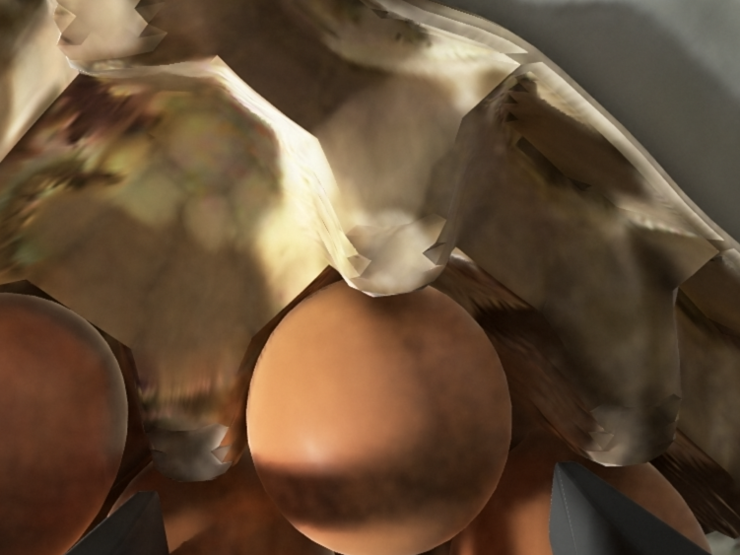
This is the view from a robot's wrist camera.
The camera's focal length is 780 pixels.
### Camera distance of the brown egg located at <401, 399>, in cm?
10.3 cm

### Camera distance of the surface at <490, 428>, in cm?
10.9 cm

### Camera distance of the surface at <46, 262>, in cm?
12.3 cm

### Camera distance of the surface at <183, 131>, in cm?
14.6 cm

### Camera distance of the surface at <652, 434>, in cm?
12.0 cm

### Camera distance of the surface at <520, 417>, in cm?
14.0 cm

